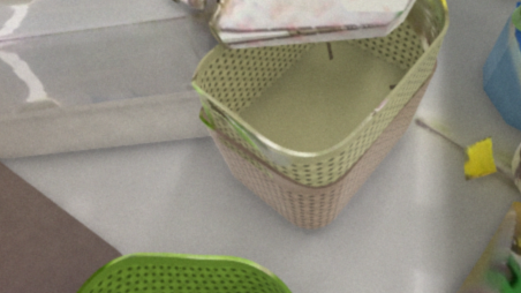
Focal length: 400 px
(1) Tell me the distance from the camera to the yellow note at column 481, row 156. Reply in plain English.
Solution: Looks like 32.2 centimeters.
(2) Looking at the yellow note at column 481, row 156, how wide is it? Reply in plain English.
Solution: Something like 2.3 centimeters.
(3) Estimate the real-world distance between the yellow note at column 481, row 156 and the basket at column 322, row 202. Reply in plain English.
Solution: 15.7 centimeters
